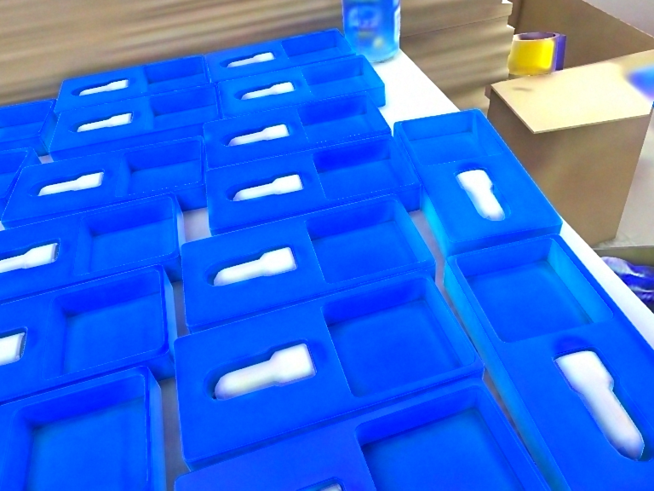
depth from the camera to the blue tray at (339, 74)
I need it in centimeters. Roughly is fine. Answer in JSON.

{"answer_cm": 58}

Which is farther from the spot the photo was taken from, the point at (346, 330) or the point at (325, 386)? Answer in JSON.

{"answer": "point at (346, 330)"}

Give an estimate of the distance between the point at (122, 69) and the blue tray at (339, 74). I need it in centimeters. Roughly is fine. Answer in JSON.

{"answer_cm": 25}

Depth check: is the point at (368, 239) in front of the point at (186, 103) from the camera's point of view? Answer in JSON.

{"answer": true}

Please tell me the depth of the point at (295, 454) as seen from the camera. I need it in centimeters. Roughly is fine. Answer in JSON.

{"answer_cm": 25}

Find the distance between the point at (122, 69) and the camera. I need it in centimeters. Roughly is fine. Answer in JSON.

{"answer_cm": 60}

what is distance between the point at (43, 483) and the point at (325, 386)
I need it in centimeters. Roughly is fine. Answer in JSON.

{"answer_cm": 16}

